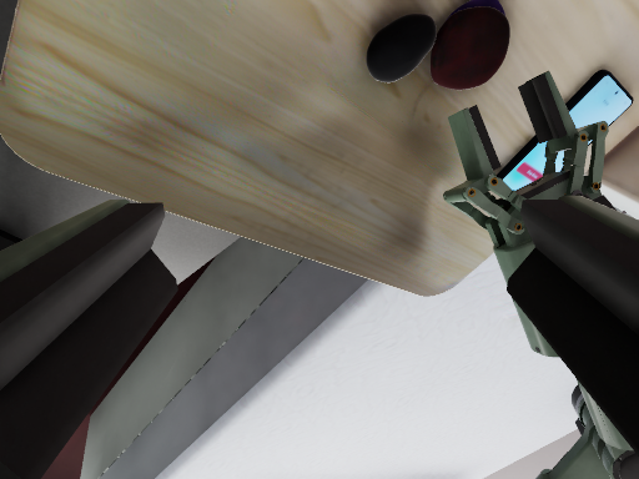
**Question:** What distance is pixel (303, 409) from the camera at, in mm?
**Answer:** 1067 mm.

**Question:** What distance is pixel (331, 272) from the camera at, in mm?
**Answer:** 894 mm.

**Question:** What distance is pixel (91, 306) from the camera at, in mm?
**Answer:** 67 mm.

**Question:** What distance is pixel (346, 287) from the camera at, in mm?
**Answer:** 840 mm.

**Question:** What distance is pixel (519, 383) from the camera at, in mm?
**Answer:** 1342 mm.

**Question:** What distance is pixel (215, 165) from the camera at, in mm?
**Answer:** 389 mm.

